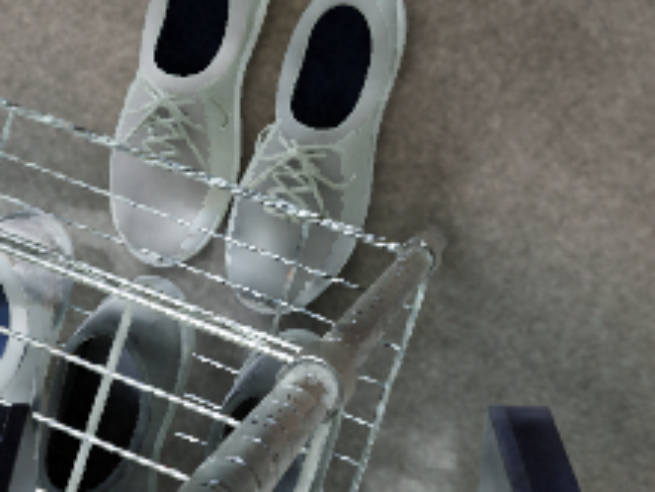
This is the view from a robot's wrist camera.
viewer distance to the wire shelf rack at column 280, row 425	471 mm
estimated depth of the light grey trainer at column 333, row 40	1098 mm
viewer distance to the spot at pixel column 546, row 303	1127 mm
the spot at pixel column 214, row 54 depth from viewpoint	1117 mm
